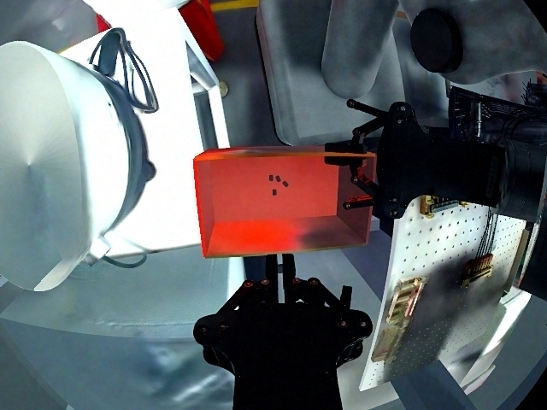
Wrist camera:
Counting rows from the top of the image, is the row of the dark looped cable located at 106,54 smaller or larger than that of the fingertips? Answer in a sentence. The row number is smaller for the dark looped cable located at 106,54.
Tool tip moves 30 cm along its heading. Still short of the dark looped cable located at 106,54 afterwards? nope
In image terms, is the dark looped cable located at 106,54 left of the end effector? yep
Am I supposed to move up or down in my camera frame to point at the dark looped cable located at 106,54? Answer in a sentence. In the camera picture, the vertical way to aim at the dark looped cable located at 106,54 is up.
